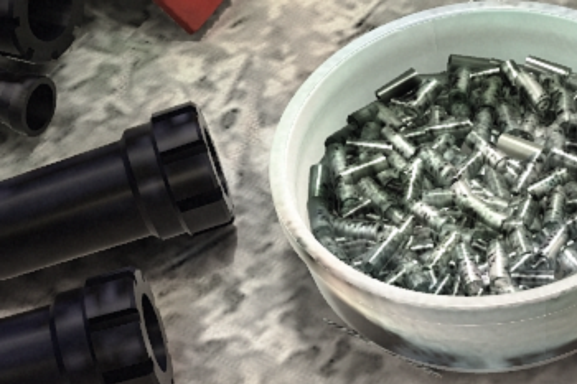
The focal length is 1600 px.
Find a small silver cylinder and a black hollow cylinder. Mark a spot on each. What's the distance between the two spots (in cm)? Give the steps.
Small silver cylinder: at (525, 81), depth ≈ 29.9 cm
Black hollow cylinder: at (28, 94), depth ≈ 32.1 cm
Gap across the image ≈ 9.8 cm
Depth gap = 32.1 - 29.9 = 2.2 cm
Straight-line distance = √(gap across the image² + depth gap²) = √(9.8² + 2.2²) = 10.0 cm
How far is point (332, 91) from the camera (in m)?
0.298
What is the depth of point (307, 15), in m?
0.345
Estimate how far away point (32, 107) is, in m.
0.332
